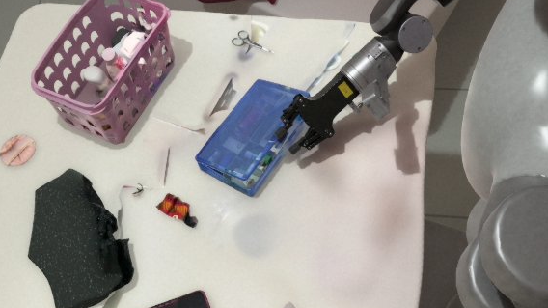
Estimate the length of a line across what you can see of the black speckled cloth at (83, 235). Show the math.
Physical span ~ 16.1 cm
Opposite edges: (33, 261), (116, 219)
Span in the image = sqrt((116 - 33)**2 + (261 - 219)**2) = 93 px
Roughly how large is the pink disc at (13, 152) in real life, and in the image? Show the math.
Physical span ~ 7.0 cm
Opposite edges: (0, 159), (34, 142)
Span in the image = sqrt((34 - 0)**2 + (159 - 142)**2) = 38 px
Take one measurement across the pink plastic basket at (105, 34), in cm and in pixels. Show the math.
Physical span ~ 20.0 cm
Opposite edges: (62, 29), (156, 91)
Span in the image = sqrt((156 - 62)**2 + (91 - 29)**2) = 113 px
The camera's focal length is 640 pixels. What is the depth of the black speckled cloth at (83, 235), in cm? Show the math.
Distance = focal length * physical span / span in the image = 640 * 16.1 / 93 = 110.8 cm
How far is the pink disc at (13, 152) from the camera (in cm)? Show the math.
Distance = focal length * physical span / span in the image = 640 * 7.0 / 38 = 117.9 cm
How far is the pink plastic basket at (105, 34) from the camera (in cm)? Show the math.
Distance = focal length * physical span / span in the image = 640 * 20.0 / 113 = 113.3 cm
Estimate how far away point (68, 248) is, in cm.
107.4
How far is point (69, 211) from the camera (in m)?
1.11
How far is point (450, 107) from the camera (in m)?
2.03
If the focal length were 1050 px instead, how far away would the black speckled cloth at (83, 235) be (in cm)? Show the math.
Distance = focal length * physical span / span in the image = 1050 * 16.1 / 93 = 181.8 cm
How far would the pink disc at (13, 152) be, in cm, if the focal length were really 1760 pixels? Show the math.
Distance = focal length * physical span / span in the image = 1760 * 7.0 / 38 = 324.2 cm
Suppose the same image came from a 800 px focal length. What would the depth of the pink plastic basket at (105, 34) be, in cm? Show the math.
Distance = focal length * physical span / span in the image = 800 * 20.0 / 113 = 141.6 cm
